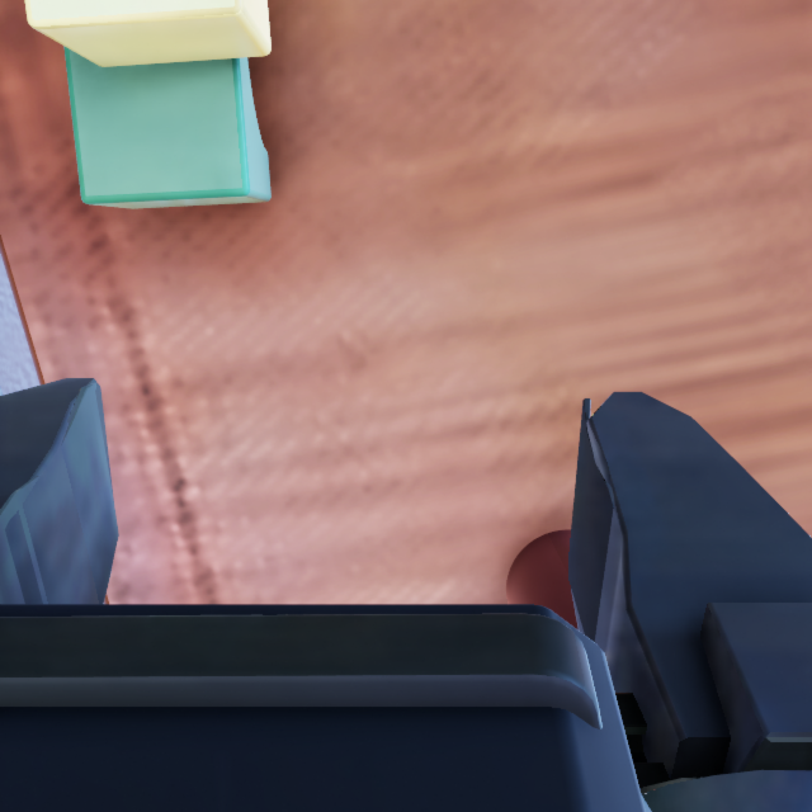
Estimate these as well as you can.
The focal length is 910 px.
What's the distance from my viewpoint to the green block near x=147, y=127? 15.6 centimeters
Is the spot at pixel x=230, y=364 still farther away than 6.3 centimeters along the line the tool tip is pointing? yes
Is the green block near x=147, y=127 found on the right side of the jaws from the camera's view? no
